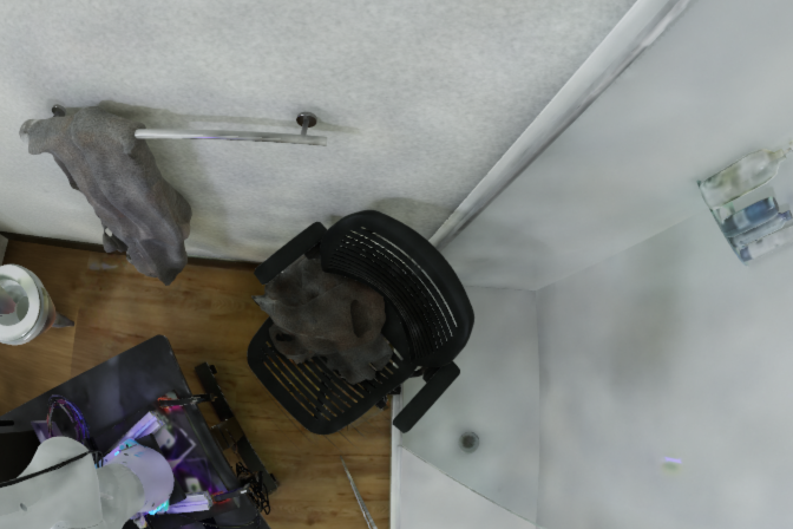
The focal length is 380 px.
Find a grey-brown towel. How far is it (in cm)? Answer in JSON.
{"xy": [323, 314], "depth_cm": 107.4}
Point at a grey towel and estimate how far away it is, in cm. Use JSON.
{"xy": [138, 227], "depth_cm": 82.6}
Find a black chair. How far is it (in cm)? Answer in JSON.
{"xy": [413, 317], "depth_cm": 102.6}
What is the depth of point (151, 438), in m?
0.641
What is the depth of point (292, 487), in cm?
134.5
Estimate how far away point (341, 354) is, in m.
1.097
